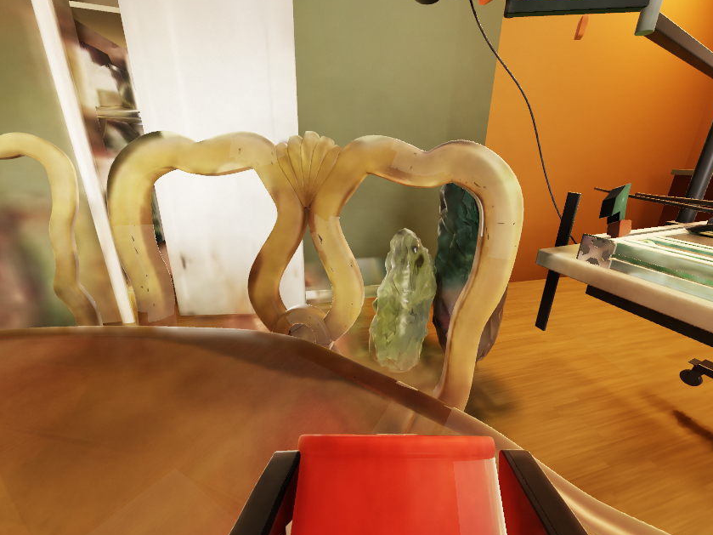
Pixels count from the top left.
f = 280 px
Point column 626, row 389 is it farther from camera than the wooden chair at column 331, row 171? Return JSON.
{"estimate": true}

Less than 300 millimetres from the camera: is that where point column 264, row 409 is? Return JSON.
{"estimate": true}

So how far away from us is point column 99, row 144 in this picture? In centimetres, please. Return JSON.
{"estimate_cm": 141.2}

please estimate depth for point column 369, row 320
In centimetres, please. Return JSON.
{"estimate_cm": 166.4}

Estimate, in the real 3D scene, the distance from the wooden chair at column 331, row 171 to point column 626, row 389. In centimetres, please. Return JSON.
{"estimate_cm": 157.2}

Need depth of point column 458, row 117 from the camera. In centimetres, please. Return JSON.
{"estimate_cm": 157.6}

